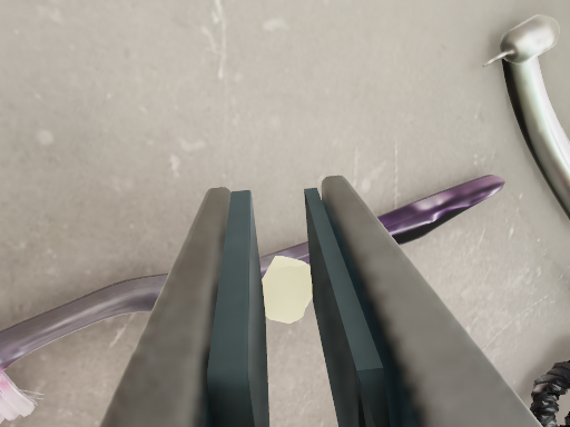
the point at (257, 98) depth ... 13.5 centimeters
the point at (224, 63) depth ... 12.9 centimeters
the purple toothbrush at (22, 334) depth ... 11.3 centimeters
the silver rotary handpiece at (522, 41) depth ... 15.4 centimeters
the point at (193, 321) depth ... 4.2 centimeters
